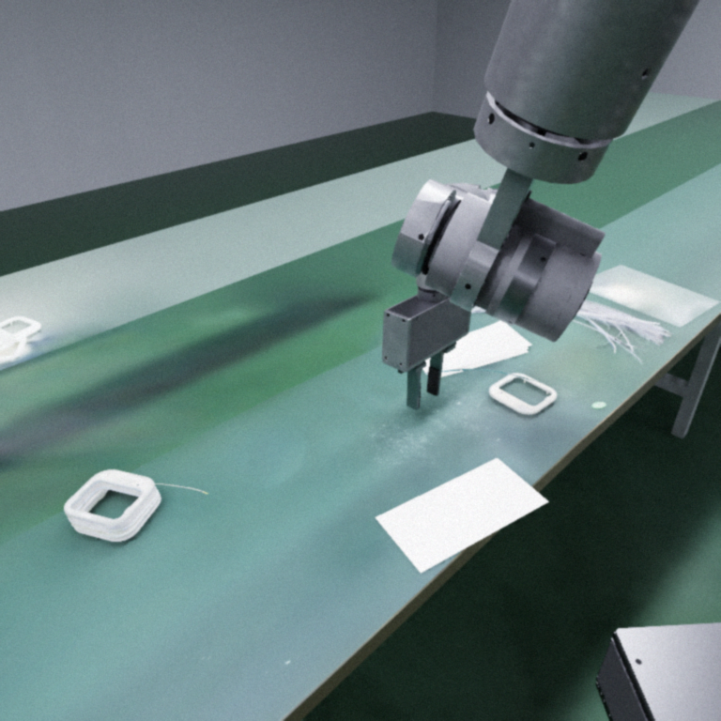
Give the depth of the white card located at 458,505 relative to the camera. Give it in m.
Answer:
0.79 m
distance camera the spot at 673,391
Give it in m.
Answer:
2.01 m
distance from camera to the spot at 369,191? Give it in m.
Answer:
1.93 m
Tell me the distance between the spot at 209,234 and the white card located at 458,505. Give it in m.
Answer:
1.15 m
